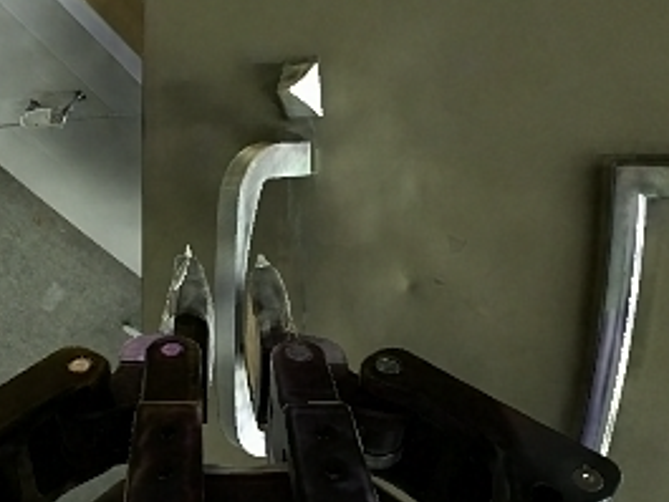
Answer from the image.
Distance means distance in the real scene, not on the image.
<question>So how far is the spot at (79, 74) from the spot at (516, 467)?</question>
<answer>49.6 cm</answer>
<question>Give me the depth of the spot at (508, 450).</question>
<answer>9.8 cm</answer>
<question>What's the camera depth reading for the spot at (183, 87)?</question>
<answer>20.7 cm</answer>
<question>I need to know which is nearer the camera, the spot at (516, 467) or the spot at (551, 117).</question>
<answer>the spot at (516, 467)</answer>
<question>Find the depth of the spot at (614, 87).</question>
<answer>11.3 cm</answer>
<question>Depth of the spot at (382, 316) from the viewer?</question>
<answer>16.1 cm</answer>
